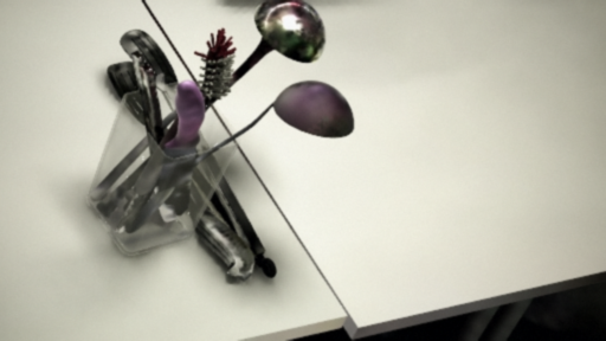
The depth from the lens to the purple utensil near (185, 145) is 214 centimetres.
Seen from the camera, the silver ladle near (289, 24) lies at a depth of 223 centimetres.
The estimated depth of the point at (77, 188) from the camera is 232 centimetres.
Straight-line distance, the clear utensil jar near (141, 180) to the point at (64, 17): 39 centimetres.
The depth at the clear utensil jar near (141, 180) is 221 centimetres.
